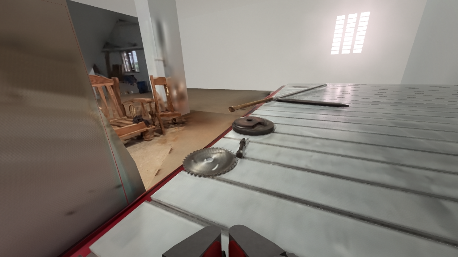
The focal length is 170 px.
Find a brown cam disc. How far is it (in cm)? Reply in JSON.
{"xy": [243, 122], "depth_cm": 53.6}
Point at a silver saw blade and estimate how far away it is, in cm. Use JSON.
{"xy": [222, 157], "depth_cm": 37.4}
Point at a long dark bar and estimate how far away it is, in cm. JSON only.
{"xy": [317, 103], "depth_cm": 82.0}
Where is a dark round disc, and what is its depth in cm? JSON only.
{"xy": [256, 130], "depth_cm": 49.0}
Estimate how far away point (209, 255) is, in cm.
12.8
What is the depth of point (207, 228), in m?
0.156
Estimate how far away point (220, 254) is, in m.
0.143
